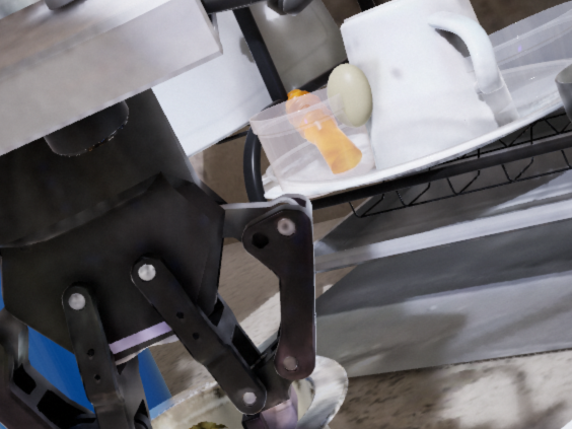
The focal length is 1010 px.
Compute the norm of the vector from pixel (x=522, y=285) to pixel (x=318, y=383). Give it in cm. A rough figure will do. 26 centimeters.
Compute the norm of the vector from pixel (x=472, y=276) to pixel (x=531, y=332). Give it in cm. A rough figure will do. 12 centimeters.
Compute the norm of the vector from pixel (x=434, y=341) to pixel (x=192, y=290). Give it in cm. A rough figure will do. 28 centimeters.
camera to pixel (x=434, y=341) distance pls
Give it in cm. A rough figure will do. 59 centimeters.
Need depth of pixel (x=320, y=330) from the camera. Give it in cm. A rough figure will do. 69 centimeters.
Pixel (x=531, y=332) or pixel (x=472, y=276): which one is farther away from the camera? Pixel (x=472, y=276).
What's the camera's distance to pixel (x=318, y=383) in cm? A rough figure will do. 39 centimeters.
